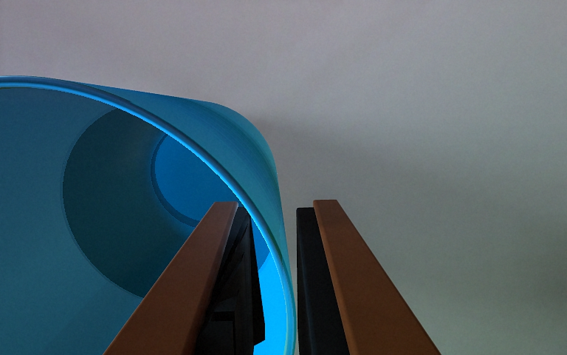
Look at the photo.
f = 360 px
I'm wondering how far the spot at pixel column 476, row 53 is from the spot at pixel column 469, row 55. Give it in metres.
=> 0.002 m
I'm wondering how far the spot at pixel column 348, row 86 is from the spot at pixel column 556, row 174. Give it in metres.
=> 0.081 m
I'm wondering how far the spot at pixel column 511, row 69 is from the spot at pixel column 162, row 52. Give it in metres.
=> 0.119 m
